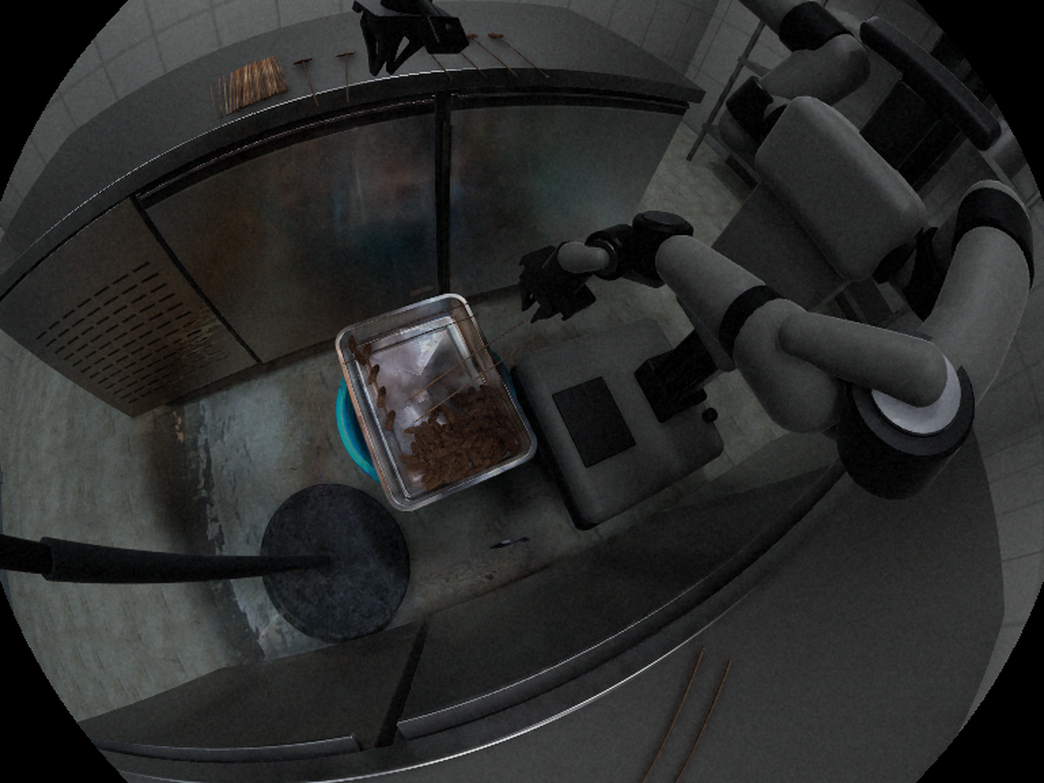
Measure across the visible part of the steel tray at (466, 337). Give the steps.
Real span ≈ 29.2 cm
Edge pixels: (360, 427), (500, 367)
Apparent span = √((500 − 360)² + (427 − 367)²) = 152 px
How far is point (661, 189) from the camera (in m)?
1.723
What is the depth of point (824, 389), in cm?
17.0
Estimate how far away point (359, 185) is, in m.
0.608
